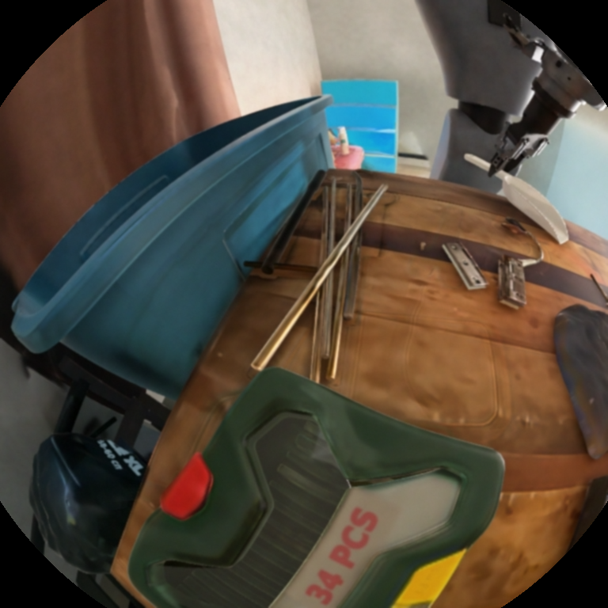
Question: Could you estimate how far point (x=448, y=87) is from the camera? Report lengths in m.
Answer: around 0.299m

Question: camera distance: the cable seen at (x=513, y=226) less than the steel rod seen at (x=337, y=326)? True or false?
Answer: false

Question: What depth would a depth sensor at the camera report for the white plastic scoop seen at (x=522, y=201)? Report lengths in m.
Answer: around 0.251m

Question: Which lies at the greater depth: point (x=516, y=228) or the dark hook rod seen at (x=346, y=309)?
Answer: point (x=516, y=228)

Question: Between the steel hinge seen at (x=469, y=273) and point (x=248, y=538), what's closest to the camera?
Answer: point (x=248, y=538)

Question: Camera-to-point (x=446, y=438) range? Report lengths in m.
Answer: around 0.093m

